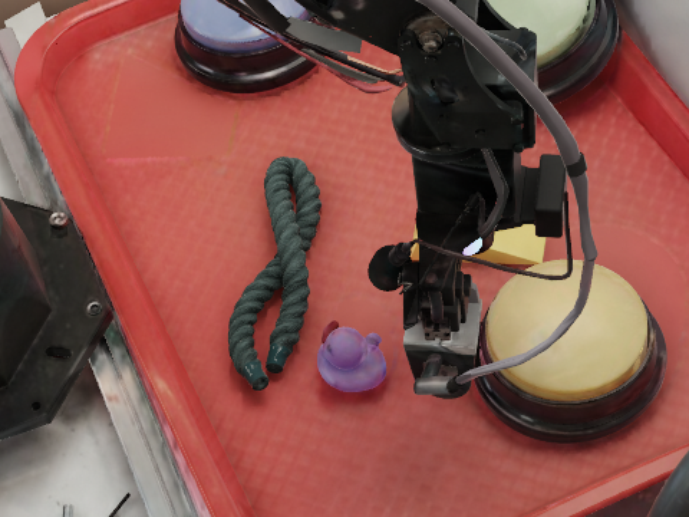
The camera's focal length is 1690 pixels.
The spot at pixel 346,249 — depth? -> About 836 mm
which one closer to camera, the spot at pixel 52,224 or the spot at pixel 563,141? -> The spot at pixel 563,141
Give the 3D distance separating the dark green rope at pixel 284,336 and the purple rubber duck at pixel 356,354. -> About 47 mm
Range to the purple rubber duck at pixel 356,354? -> About 759 mm
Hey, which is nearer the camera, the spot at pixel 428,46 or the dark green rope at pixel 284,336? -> The spot at pixel 428,46
